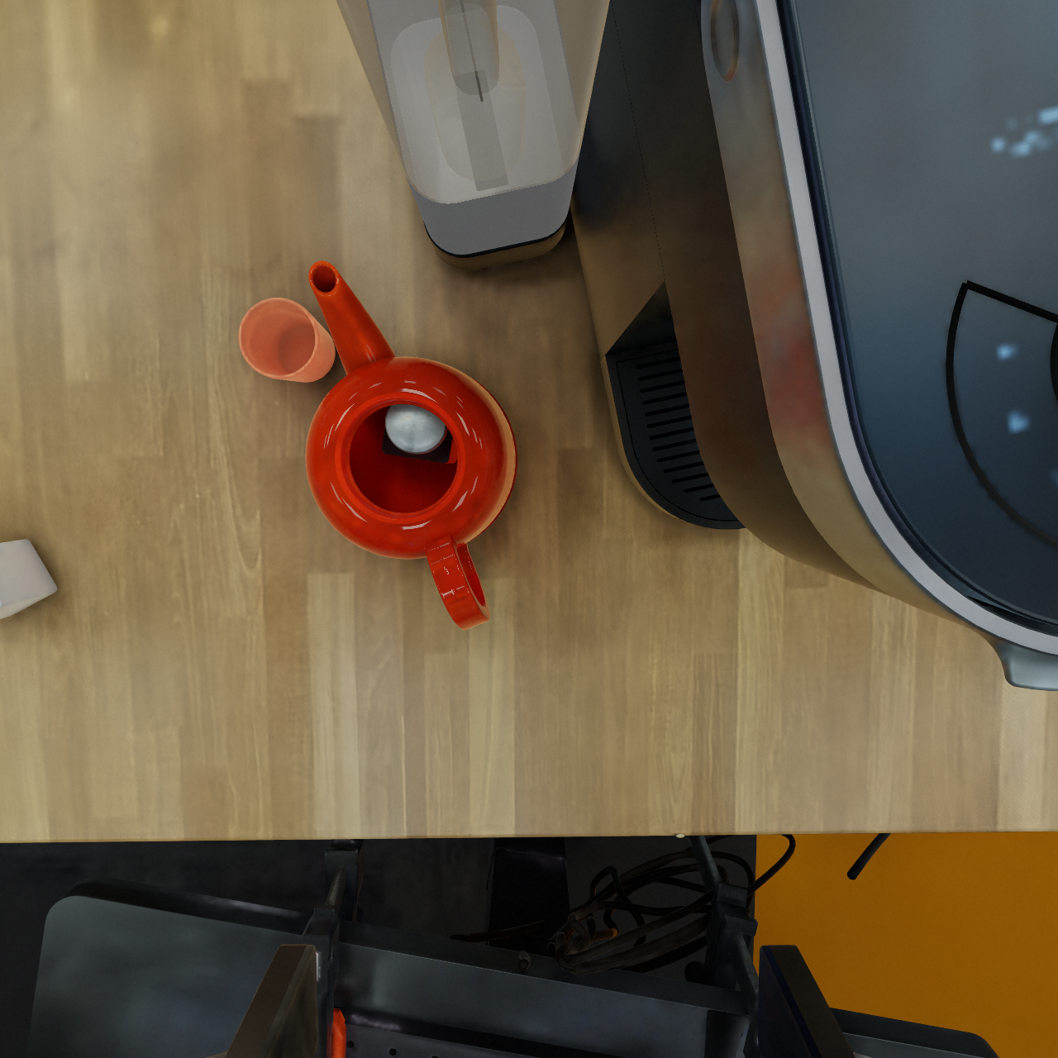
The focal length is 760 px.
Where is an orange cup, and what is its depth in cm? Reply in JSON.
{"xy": [301, 344], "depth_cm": 43.5}
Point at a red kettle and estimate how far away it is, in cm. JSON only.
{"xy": [345, 464], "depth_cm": 36.7}
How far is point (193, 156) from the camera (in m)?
0.428
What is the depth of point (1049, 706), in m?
0.463
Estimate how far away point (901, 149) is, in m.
0.135
